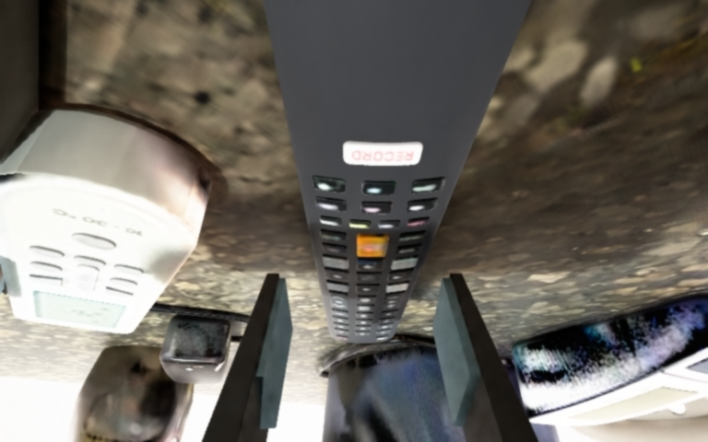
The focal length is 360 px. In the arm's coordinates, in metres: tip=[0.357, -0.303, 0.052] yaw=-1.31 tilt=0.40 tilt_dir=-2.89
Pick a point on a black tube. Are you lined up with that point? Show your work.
Black tube: at (332, 360)
Spot straight below the gripper: (363, 288)
Error right in the image: about -0.022 m
Error up in the image: about -0.184 m
Image right, in the arm's axes = (cos(yaw), sin(yaw)) = (cos(-1.31), sin(-1.31)) = (0.258, -0.966)
Image up, in the arm's axes = (-sin(yaw), cos(yaw)) = (0.966, 0.258)
Move = error right * image right + error up * image up = -0.022 * (0.258, -0.966) + (-0.184) * (0.966, 0.258) = (-0.183, -0.026) m
Target = tip + move = (0.357, -0.303) + (-0.183, -0.026) = (0.174, -0.329) m
Distance to move = sqrt((-0.183)^2 + (-0.026)^2) = 0.185 m
Lined up (within 0.02 m)? 0.185 >= 0.02, so no
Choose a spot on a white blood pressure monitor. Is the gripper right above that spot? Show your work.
White blood pressure monitor: at (640, 365)
Spot straight below the gripper: (363, 288)
Error right in the image: about 0.150 m
Error up in the image: about -0.074 m
Image right, in the arm's axes = (cos(yaw), sin(yaw)) = (cos(-1.31), sin(-1.31)) = (0.258, -0.966)
Image up, in the arm's axes = (-sin(yaw), cos(yaw)) = (0.966, 0.258)
Move = error right * image right + error up * image up = 0.150 * (0.258, -0.966) + (-0.074) * (0.966, 0.258) = (-0.033, -0.164) m
Target = tip + move = (0.357, -0.303) + (-0.033, -0.164) = (0.324, -0.467) m
Distance to move = sqrt((-0.033)^2 + (-0.164)^2) = 0.167 m
Lined up (within 0.02 m)? 0.167 >= 0.02, so no
